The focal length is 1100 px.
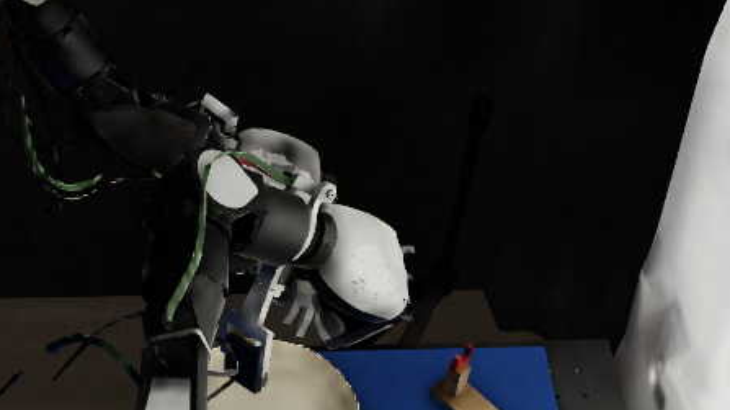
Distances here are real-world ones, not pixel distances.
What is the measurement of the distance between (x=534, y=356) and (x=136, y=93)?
509 mm

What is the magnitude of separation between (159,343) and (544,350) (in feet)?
1.936

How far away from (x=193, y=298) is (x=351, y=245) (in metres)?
0.191

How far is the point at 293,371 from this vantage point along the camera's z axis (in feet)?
3.704

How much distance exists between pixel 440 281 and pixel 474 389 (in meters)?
0.775

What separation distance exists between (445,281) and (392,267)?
1006 millimetres

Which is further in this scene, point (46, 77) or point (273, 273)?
point (46, 77)

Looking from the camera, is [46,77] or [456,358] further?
[456,358]

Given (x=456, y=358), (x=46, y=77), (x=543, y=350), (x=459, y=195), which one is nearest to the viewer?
(x=46, y=77)

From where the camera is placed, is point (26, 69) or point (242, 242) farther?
point (26, 69)

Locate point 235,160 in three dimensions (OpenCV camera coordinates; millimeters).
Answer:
(-93, -32, 791)

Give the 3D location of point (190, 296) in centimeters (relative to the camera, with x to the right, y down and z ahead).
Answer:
(-11.3, 5.9, 70.4)

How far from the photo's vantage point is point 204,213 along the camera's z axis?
2.393 ft

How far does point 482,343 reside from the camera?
3.869 ft

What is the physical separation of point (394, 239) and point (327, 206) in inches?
3.68

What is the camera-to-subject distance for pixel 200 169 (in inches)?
29.81

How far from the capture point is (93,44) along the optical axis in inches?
35.93

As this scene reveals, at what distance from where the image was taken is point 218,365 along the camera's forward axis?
1.119 meters

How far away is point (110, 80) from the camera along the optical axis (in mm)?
918

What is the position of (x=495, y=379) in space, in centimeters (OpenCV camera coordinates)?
(13.7, 18.3, 115.1)

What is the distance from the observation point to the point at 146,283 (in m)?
0.724

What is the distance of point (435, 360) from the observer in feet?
3.806

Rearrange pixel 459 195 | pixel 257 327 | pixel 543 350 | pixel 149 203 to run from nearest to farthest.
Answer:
pixel 149 203, pixel 257 327, pixel 543 350, pixel 459 195
